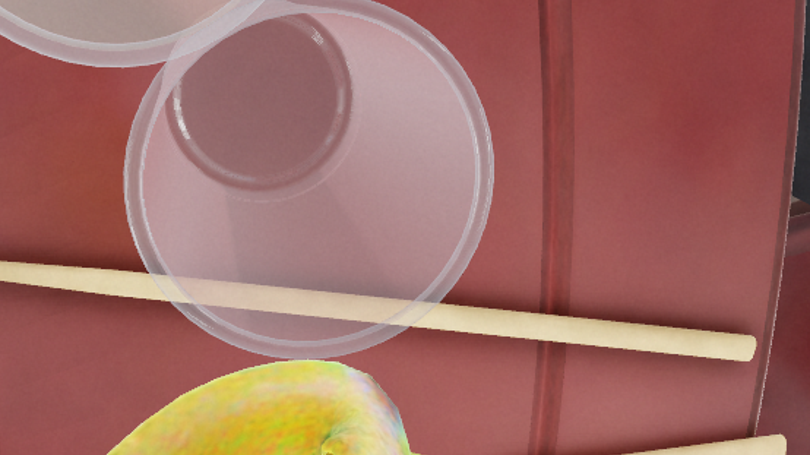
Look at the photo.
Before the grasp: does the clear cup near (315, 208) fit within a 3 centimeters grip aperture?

no

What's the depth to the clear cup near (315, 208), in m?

That's 0.280 meters.

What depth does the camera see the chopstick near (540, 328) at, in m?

0.321 meters from the camera.

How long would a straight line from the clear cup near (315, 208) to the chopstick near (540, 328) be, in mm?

Roughly 77 millimeters in a straight line.

